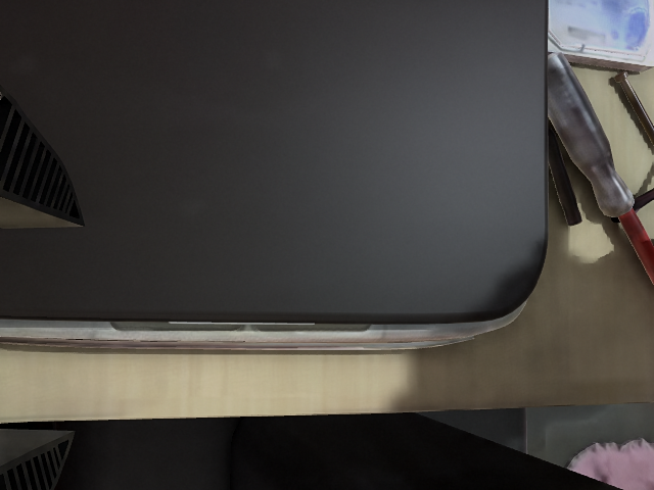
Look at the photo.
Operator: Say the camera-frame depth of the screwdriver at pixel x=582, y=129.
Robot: 32.5 cm
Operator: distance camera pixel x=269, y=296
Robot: 25.1 cm
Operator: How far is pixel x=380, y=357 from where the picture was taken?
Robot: 30.1 cm
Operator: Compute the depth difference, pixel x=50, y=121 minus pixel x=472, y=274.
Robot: -4.6 cm
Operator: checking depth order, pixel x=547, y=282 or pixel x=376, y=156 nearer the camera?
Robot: pixel x=376, y=156
